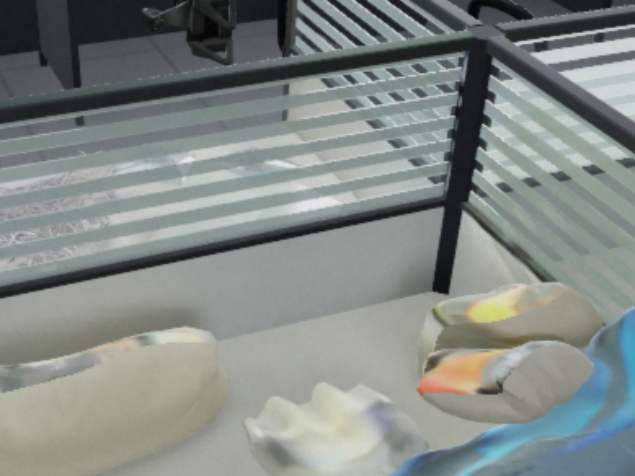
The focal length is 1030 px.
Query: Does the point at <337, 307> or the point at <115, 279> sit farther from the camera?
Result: The point at <337, 307>.
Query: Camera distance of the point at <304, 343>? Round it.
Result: 1.3 metres.
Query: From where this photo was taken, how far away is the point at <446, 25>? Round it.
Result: 1.2 metres.
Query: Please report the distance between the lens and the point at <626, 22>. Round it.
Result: 1.3 metres.
